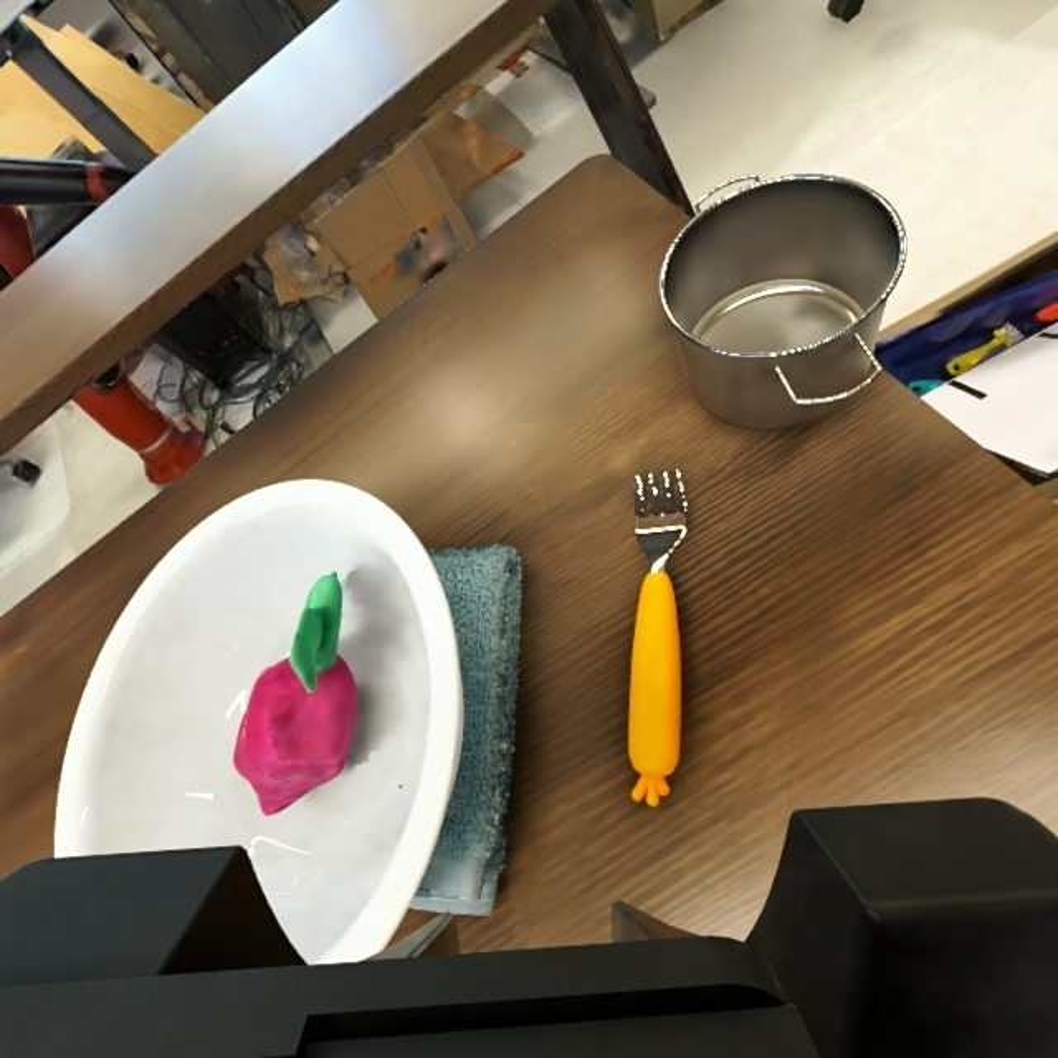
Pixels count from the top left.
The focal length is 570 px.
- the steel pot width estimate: 9.3 cm
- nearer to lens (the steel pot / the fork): The fork
